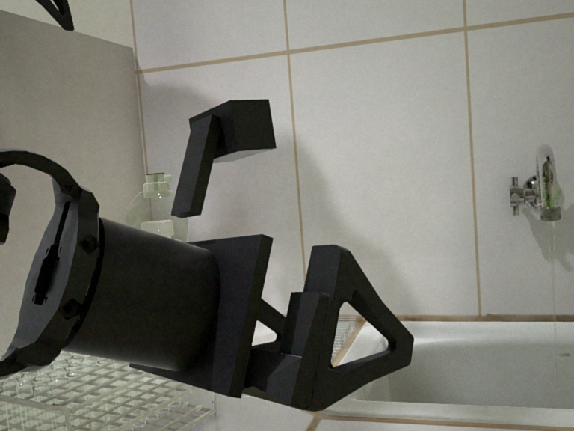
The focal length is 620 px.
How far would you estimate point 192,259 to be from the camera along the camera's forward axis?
26.8 cm

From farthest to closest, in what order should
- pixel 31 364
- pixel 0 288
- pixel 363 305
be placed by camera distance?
pixel 0 288, pixel 363 305, pixel 31 364

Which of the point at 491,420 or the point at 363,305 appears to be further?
the point at 491,420

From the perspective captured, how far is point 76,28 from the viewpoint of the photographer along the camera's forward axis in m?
1.36

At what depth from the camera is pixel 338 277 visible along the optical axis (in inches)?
10.00

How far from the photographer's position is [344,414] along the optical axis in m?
0.57

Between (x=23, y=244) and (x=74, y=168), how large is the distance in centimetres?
13.7

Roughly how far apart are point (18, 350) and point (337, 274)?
0.12m

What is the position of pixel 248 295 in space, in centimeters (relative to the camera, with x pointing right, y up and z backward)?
(-1.5, -3.2, -24.9)

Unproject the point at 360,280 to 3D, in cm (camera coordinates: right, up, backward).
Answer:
(3.2, -2.8, -26.9)

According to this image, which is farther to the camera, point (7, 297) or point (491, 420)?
point (7, 297)

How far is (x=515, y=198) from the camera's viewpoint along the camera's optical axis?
0.76 meters

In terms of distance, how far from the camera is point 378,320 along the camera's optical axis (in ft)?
0.93

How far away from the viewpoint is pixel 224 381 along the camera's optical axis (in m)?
0.24

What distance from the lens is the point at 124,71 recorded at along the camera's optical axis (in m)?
0.94

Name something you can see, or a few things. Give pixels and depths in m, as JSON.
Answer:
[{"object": "chrome tap", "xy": [552, 212], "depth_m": 0.618}]

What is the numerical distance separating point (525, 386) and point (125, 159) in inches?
25.34

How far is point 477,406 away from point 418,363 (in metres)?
0.25
